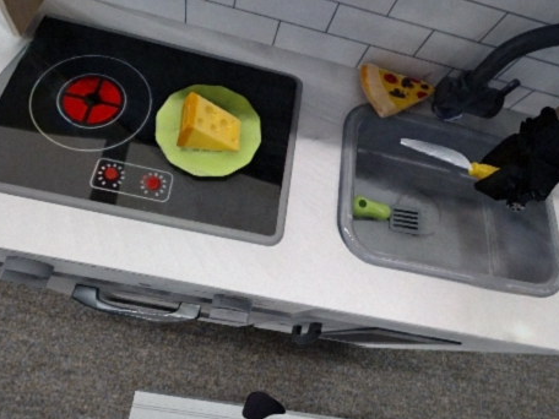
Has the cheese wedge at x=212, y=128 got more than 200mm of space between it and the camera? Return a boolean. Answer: true
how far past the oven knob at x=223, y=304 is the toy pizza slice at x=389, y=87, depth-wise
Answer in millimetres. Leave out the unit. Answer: 71
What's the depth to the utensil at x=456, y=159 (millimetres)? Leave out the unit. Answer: 362
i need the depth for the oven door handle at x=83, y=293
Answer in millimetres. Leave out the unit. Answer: 388
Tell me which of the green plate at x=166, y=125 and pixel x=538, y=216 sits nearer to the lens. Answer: green plate at x=166, y=125
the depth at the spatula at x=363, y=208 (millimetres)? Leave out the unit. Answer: 404
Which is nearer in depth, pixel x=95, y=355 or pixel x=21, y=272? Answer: pixel x=21, y=272
